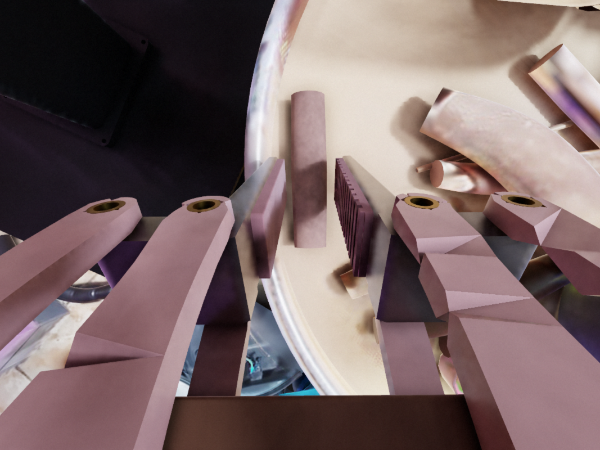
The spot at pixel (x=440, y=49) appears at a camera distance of 0.118 metres.
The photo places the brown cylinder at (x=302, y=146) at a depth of 0.112 metres.
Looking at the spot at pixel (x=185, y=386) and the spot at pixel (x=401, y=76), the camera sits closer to the spot at pixel (x=401, y=76).
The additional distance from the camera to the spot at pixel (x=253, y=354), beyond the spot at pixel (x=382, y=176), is 0.388 metres.
